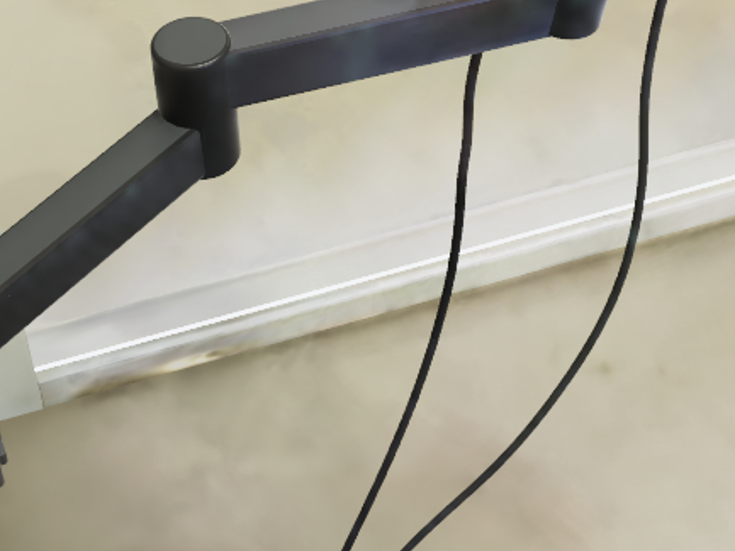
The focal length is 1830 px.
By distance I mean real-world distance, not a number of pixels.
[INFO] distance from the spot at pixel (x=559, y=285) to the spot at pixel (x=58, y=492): 60 centimetres
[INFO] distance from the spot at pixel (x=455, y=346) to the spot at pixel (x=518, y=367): 7 centimetres
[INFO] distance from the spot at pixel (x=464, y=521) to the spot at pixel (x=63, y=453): 43 centimetres
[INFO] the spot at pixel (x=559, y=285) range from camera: 206 centimetres
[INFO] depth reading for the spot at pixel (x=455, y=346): 200 centimetres
